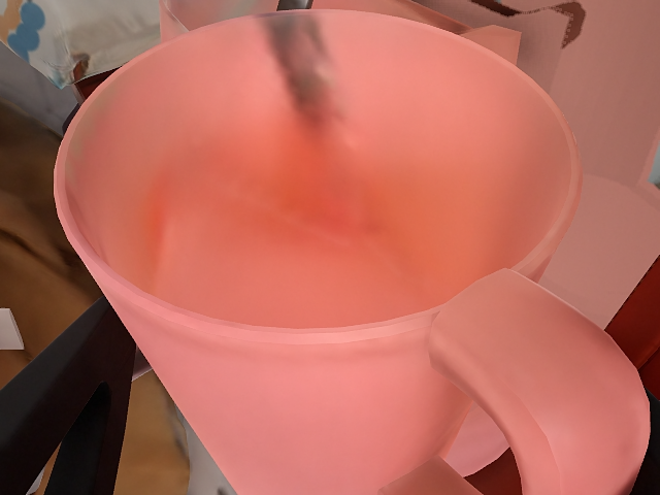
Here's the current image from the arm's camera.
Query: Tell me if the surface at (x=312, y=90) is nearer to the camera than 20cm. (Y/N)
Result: Y.
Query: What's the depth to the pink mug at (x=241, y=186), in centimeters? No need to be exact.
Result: 14cm.
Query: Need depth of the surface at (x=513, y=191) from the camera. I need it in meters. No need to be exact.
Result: 0.11m.
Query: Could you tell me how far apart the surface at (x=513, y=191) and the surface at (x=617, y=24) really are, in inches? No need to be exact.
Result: 3in.
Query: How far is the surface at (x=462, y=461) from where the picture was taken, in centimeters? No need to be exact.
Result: 19cm.
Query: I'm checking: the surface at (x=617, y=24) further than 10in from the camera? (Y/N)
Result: N.
